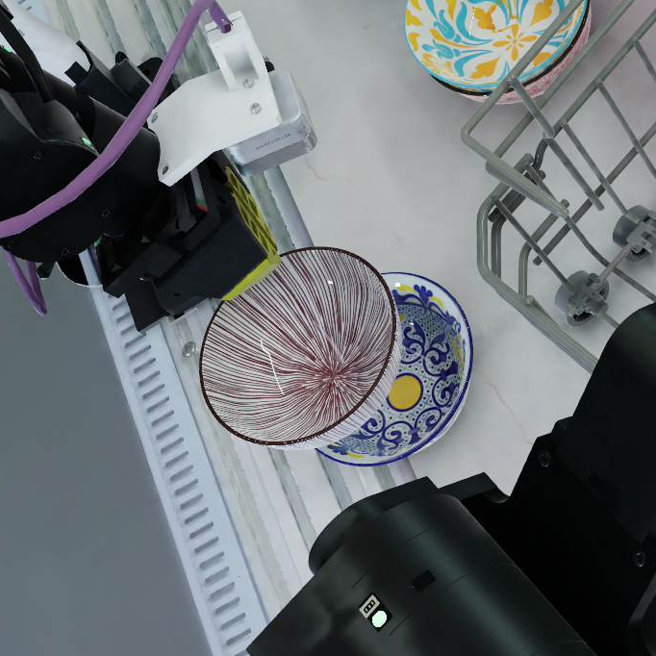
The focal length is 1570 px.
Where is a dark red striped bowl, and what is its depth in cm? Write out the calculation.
Position in the image: (324, 325)
Edges: (218, 422), (388, 286)
Span in pixels = sqrt((388 - 218)**2 + (422 - 286)**2) = 218 px
Physical span ~ 11.5 cm
Depth = focal length * physical span / span in pixels = 1570 * 11.5 / 218 = 82.8 cm
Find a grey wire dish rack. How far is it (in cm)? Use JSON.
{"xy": [634, 234], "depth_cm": 91.8}
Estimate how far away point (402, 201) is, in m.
1.04
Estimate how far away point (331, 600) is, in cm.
40.9
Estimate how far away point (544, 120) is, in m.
0.79
